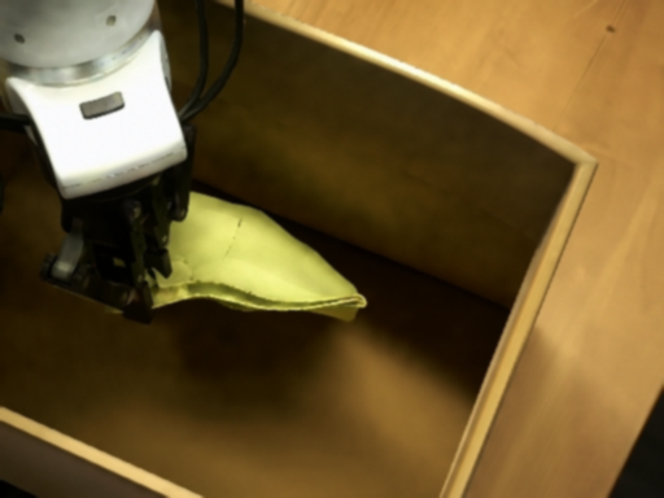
Query: I'd like the distance from the camera to the yellow towel @ <232, 253>. (in centimeters) Number only.
Result: 98.0
Query: Say the depth of pixel <549, 371>. (in centimeters) Number only.
Result: 111.9
Query: What distance is pixel <442, 14> from the camera at (centimeters)? Number only.
Result: 120.7
